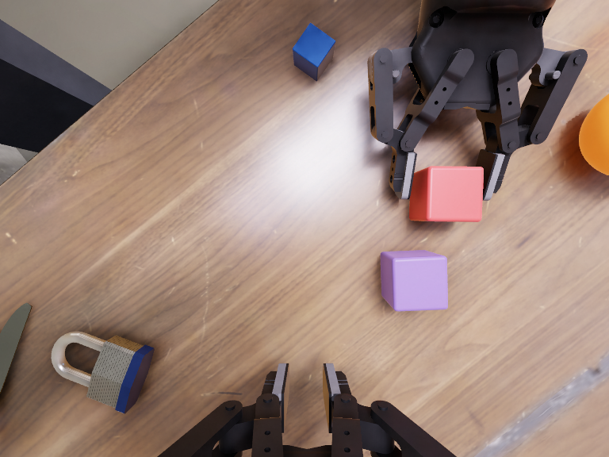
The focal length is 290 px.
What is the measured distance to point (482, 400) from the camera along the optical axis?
0.862 ft

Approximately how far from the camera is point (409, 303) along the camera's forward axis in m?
0.218

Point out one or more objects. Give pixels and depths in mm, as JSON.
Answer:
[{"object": "small blue cube", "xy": [315, 45], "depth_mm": 226}, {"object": "red block", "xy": [449, 183], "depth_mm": 213}, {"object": "purple block", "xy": [407, 280], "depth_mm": 217}]

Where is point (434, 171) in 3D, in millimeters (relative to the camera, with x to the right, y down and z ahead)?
(96, -42, 213)

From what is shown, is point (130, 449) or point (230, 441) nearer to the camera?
point (230, 441)

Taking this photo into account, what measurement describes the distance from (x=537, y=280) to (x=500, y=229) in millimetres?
56

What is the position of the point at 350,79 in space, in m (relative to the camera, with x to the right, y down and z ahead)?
(0.040, -0.130, 0.252)

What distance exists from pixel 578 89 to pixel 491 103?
0.124 meters

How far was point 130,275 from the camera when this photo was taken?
263mm

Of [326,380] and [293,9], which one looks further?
[293,9]

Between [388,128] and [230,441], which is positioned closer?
[230,441]

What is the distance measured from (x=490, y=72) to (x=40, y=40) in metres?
1.597

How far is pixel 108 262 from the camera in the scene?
0.262 metres

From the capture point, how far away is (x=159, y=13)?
3.617 ft

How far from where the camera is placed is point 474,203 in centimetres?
21.4

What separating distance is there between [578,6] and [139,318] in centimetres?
47.2

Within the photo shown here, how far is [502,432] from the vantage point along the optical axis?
0.264m

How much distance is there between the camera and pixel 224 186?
10.14 inches
